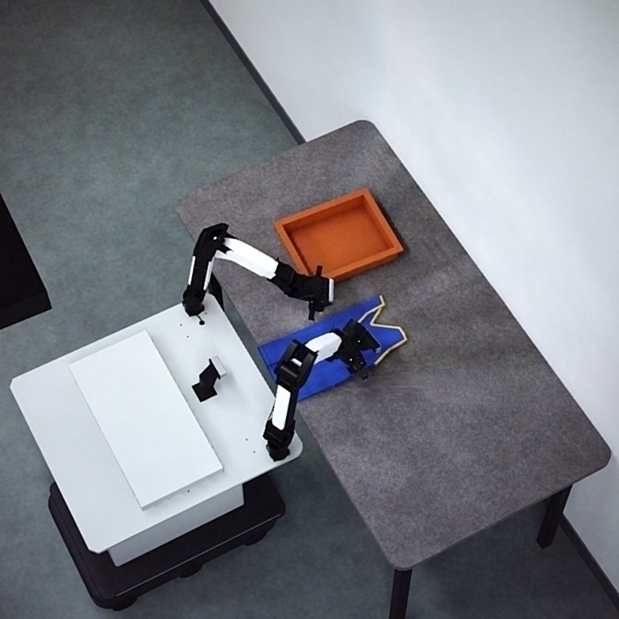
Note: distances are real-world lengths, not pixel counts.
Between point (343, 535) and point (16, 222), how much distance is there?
188.9 cm

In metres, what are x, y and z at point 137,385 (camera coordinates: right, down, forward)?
(-0.540, 0.239, 4.420)

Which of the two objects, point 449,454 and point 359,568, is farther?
point 359,568

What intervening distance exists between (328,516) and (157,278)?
3.989 feet

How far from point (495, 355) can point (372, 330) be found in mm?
400

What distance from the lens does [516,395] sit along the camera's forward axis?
4428 millimetres

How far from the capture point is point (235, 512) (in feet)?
15.987

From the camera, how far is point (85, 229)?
224.19 inches

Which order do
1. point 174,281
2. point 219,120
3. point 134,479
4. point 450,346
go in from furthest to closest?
point 219,120 > point 174,281 > point 450,346 > point 134,479

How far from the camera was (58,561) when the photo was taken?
4.940 meters

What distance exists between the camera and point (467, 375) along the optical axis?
4466 mm

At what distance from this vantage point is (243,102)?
6.041 metres

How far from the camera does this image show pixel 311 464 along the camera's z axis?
513.3 centimetres

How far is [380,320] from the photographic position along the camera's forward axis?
457.8 cm

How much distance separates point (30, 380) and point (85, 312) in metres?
1.039

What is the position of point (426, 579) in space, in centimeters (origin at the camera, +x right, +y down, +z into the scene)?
(40.7, 93.9, 489.6)

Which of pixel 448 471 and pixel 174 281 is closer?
pixel 448 471

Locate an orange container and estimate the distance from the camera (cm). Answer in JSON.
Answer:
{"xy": [309, 234], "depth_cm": 475.3}
